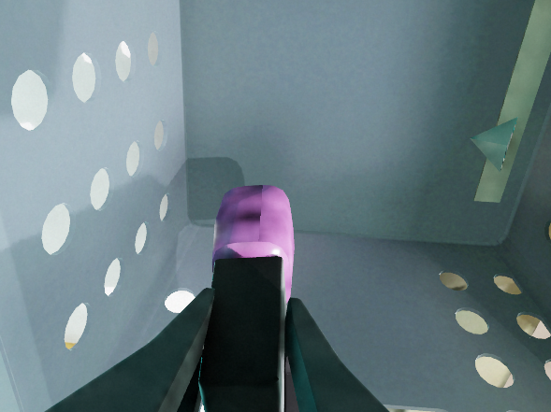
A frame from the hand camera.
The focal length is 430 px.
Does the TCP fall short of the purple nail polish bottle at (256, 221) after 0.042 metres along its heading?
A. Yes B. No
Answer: B. No
